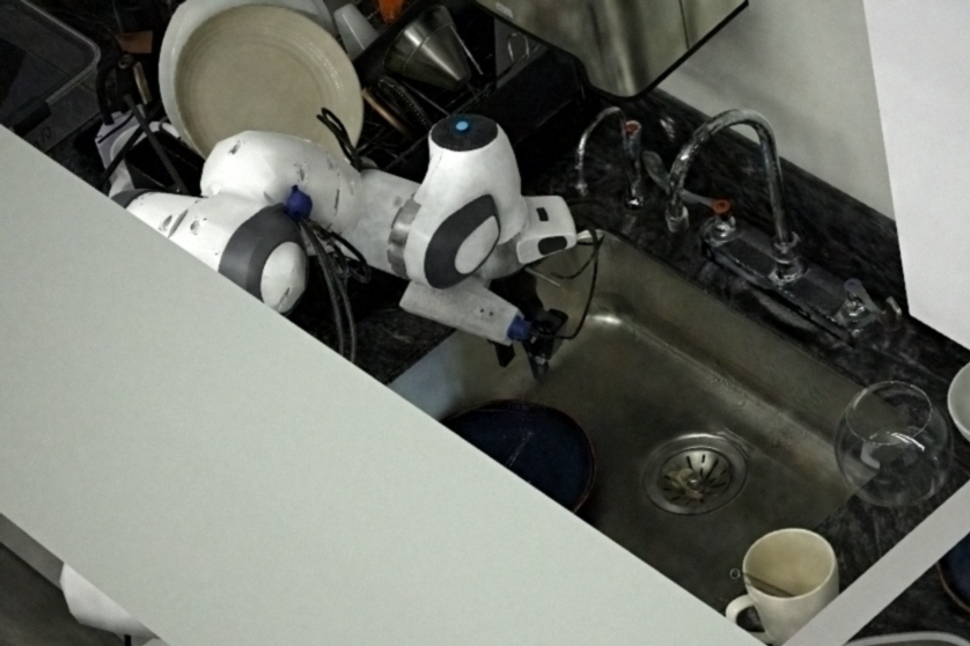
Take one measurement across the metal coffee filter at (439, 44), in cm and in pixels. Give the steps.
Actual size ≈ 8.5 cm
Endpoints: (428, 83), (449, 11)
Apparent size = sqrt((449 - 428)^2 + (83 - 11)^2) = 75 px
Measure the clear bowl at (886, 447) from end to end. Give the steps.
Actual size ≈ 13.3 cm
Endpoints: (893, 381), (893, 508)
Apparent size = 508 - 381 = 127 px
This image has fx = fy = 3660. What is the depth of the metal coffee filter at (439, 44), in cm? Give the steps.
Depth = focal length * actual size / apparent size = 3660 * 8.5 / 75 = 414.8 cm
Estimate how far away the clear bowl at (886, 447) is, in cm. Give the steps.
Depth = focal length * actual size / apparent size = 3660 * 13.3 / 127 = 383.3 cm
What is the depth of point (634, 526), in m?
4.03
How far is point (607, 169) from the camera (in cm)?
421.7
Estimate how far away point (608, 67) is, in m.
3.78
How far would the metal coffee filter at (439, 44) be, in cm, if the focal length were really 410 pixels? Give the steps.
Depth = focal length * actual size / apparent size = 410 * 8.5 / 75 = 46.5 cm
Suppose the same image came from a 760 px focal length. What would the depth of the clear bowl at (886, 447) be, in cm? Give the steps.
Depth = focal length * actual size / apparent size = 760 * 13.3 / 127 = 79.6 cm
